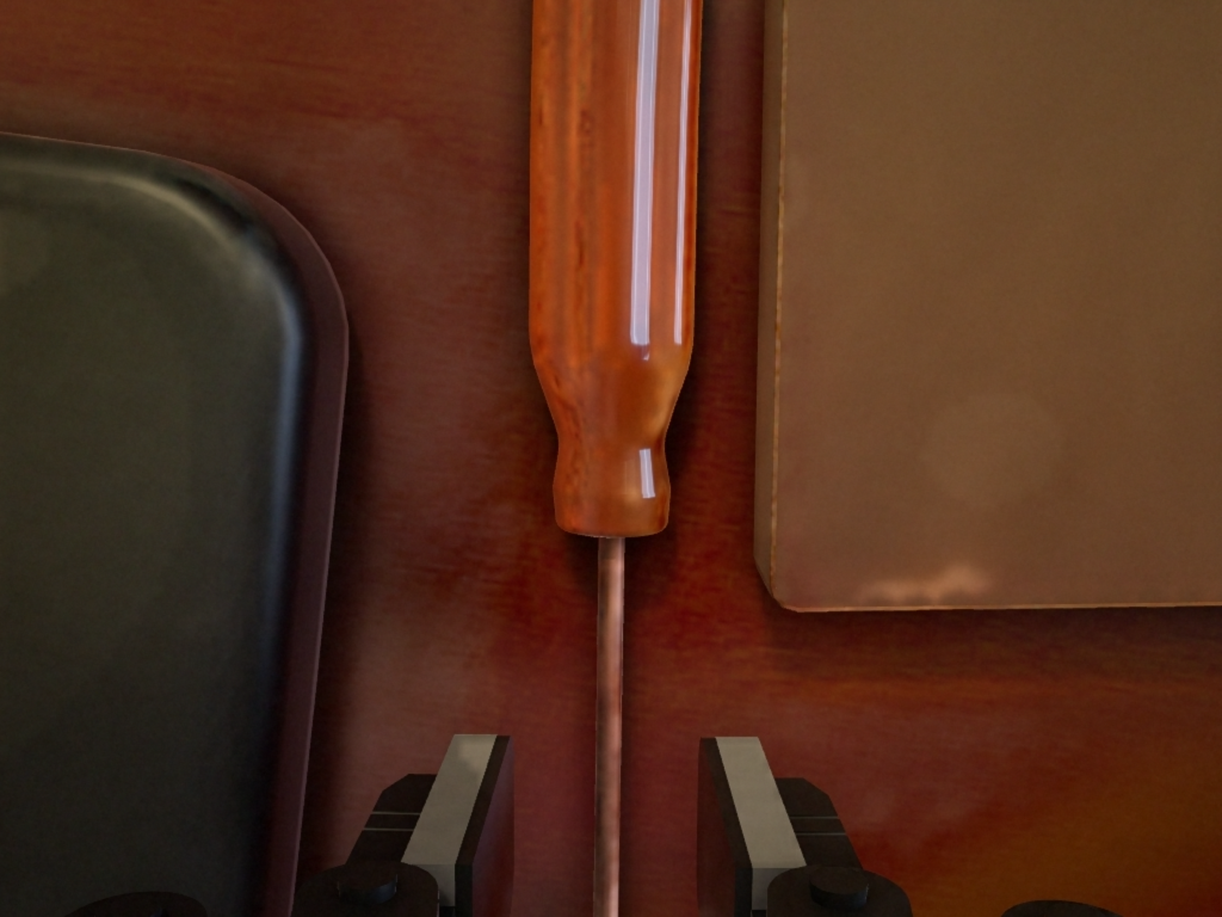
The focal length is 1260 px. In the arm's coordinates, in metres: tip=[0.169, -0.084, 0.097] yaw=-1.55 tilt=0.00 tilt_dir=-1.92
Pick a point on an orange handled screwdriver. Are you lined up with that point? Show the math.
Orange handled screwdriver: pixel (591, 118)
Where the gripper would land: (605, 721)
Offset right in the picture ≈ -0.002 m
Offset up in the picture ≈ 0.084 m
Picture right, in the arm's axes = (cos(yaw), sin(yaw)) = (cos(-1.55), sin(-1.55)) = (0.021, -1.000)
Picture up, in the arm's axes = (-sin(yaw), cos(yaw)) = (1.000, 0.021)
Move = offset right × picture right + offset up × picture up = -0.002 × (0.021, -1.000) + 0.084 × (1.000, 0.021) = (0.084, 0.004) m
New position = tip + move = (0.169, -0.084) + (0.084, 0.004) = (0.253, -0.080) m
Length of the move = √(0.084² + 0.004²) = 0.084 m
Lined up (within 0.02 m)? 0.084 ≥ 0.02, so no
